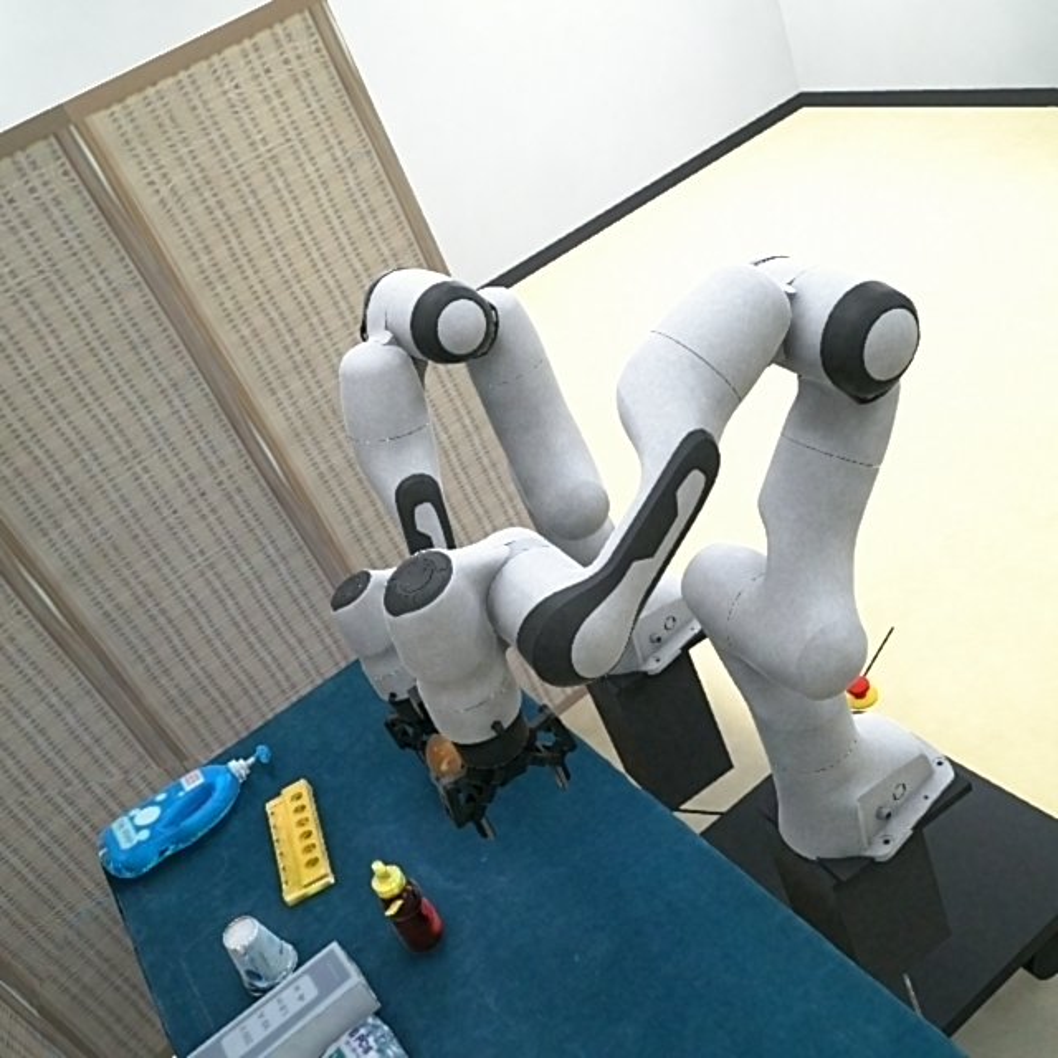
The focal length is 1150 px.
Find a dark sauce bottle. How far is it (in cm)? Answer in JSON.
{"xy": [417, 931], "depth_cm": 146.9}
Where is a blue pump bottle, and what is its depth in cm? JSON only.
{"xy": [185, 819], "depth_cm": 181.1}
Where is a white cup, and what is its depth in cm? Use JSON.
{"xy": [243, 933], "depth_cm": 152.6}
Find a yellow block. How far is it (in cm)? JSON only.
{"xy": [296, 875], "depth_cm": 168.6}
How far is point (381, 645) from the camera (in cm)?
156.6
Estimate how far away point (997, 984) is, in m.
1.734
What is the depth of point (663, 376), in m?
1.030
